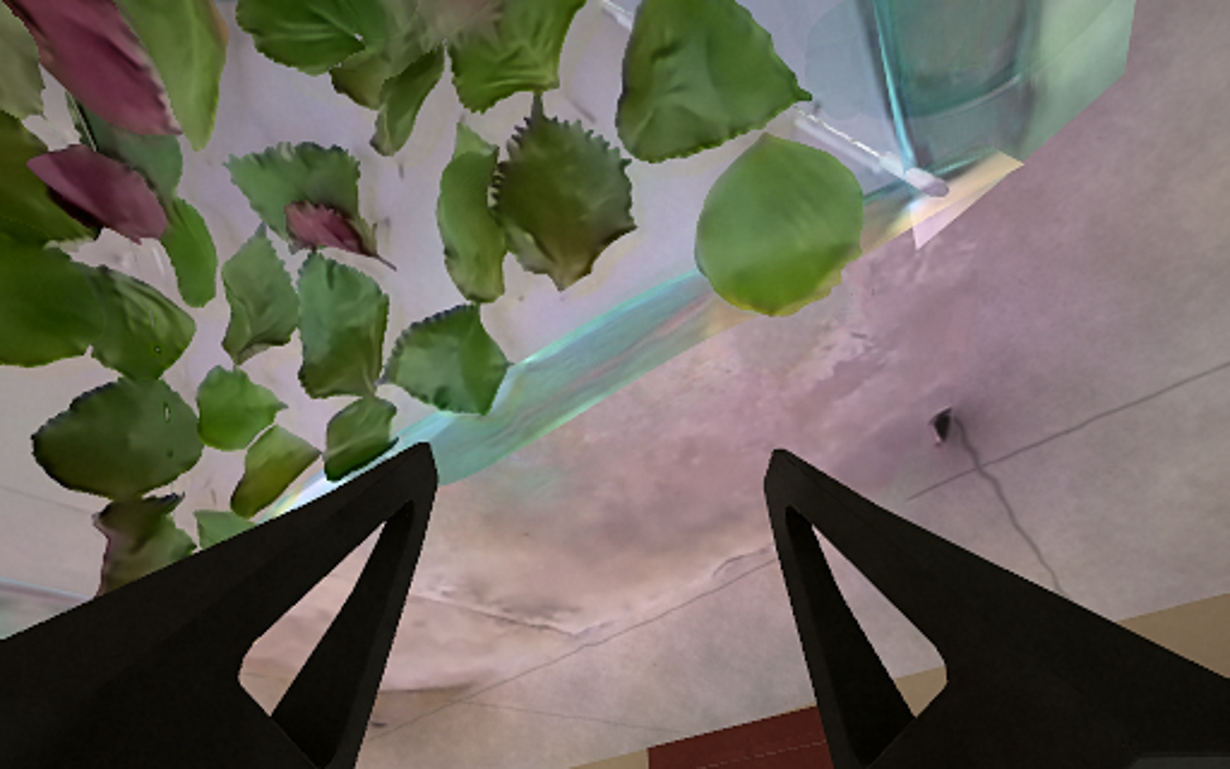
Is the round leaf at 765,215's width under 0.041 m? No
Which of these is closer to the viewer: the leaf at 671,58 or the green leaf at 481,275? The leaf
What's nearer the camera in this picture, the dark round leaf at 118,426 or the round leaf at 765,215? The round leaf
